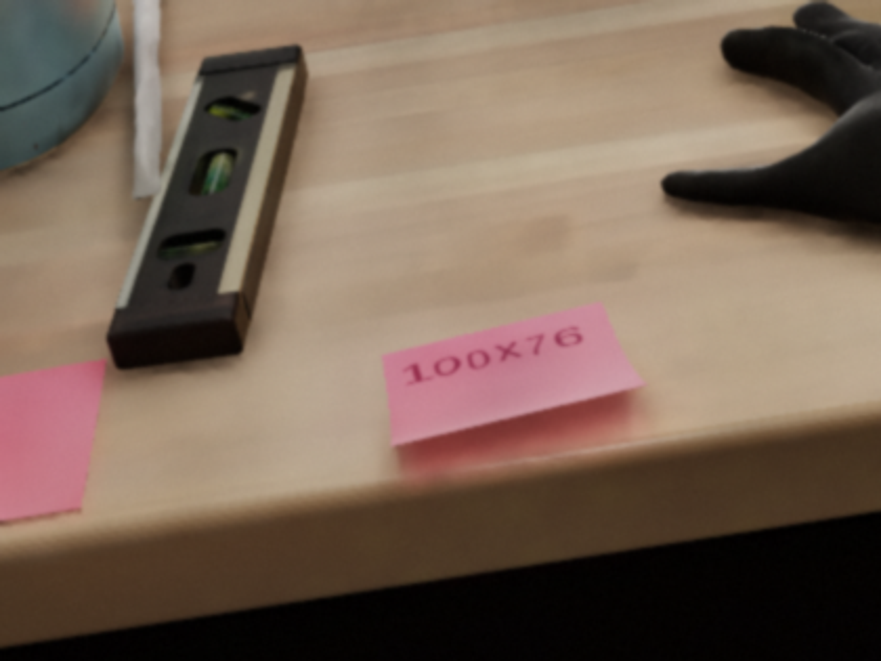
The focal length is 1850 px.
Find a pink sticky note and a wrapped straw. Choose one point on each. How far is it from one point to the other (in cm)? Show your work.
Pink sticky note: pixel (533, 374), depth: about 57.7 cm
Wrapped straw: pixel (143, 68), depth: about 78.6 cm
Difference in the image plane: about 22.3 cm
Depth difference = 78.6 - 57.7 = 20.9 cm
Distance = sqrt(difference in the image plane^2 + depth difference^2) = sqrt(22.3^2 + 20.9^2) = 30.6 cm
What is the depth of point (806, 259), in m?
0.62
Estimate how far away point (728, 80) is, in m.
0.74
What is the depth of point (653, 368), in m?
0.58
